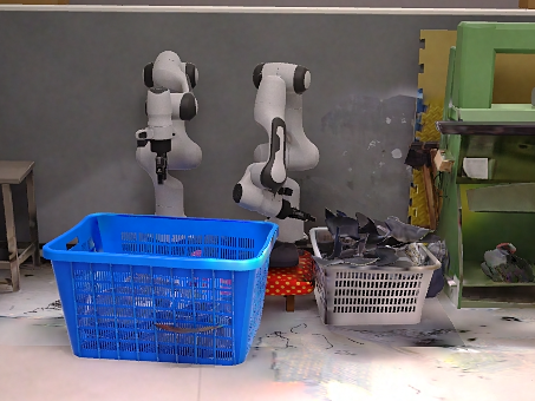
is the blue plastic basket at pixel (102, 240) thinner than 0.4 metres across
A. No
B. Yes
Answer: A.
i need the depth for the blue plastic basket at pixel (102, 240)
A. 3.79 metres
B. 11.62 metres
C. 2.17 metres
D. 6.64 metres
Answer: A.
